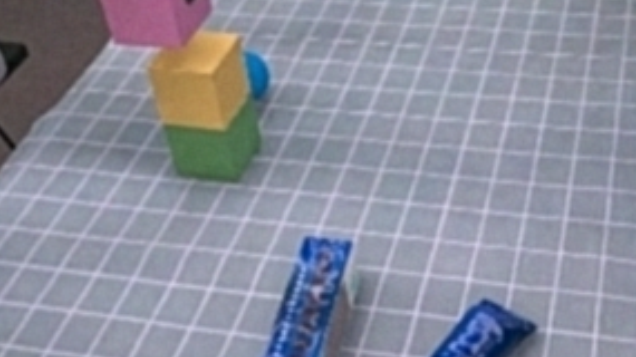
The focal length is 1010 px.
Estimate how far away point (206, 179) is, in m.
1.065
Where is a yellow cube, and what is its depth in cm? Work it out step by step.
Location: (195, 72)
Endpoints: (154, 92), (247, 74)
Size in the image = sqrt((247 - 154)^2 + (92 - 74)^2) = 95 px
True size: about 9.6 cm
Depth = focal length * true size / size in the image = 1010 * 9.6 / 95 = 102.1 cm
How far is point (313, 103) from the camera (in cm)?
116.0
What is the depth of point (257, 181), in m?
1.055
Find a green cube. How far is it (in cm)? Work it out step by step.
Location: (213, 155)
Endpoints: (171, 157), (260, 132)
Size in the image = sqrt((260 - 171)^2 + (157 - 132)^2) = 92 px
True size: about 9.9 cm
Depth = focal length * true size / size in the image = 1010 * 9.9 / 92 = 108.7 cm
